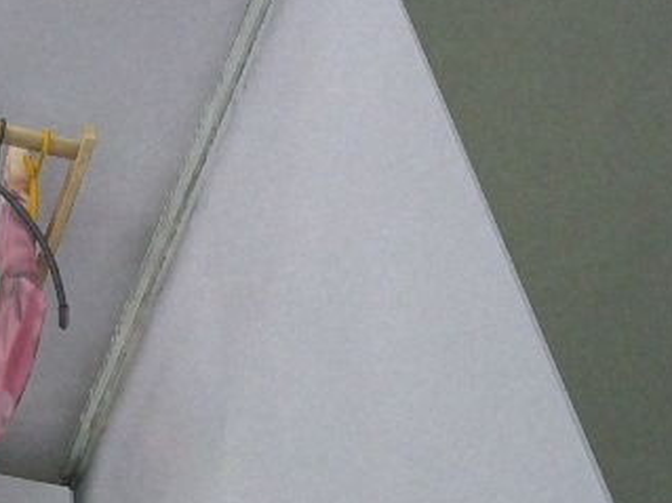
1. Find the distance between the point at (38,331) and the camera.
1.64 m.
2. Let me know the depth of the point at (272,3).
1.81 m.
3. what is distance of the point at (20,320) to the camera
1.64 m.
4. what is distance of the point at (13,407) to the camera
1.68 m.
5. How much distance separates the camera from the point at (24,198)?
1.75 m.
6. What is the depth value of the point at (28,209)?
1.74 m.
